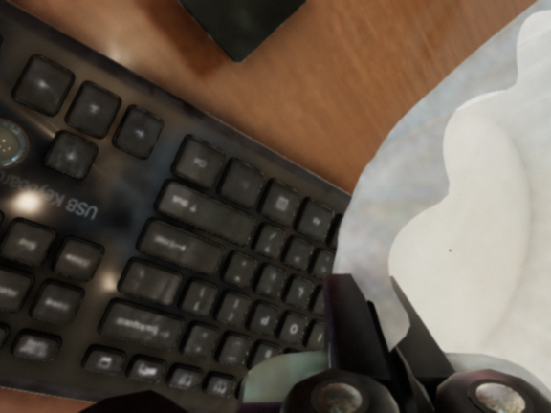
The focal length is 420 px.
viewer distance to the spot at <63, 240>: 0.18 m.
measured depth of the spot at <164, 165>: 0.19 m.
the spot at <246, 252> distance from lens: 0.21 m.
the spot at <247, 3> camera distance: 0.20 m.
lens-to-spot at <432, 228> distance: 0.13 m.
the spot at <299, 327> z distance from camera: 0.23 m.
measured depth of the spot at <220, 211>: 0.20 m.
straight-line distance the spot at <247, 3> to the spot at <63, 240>: 0.13 m.
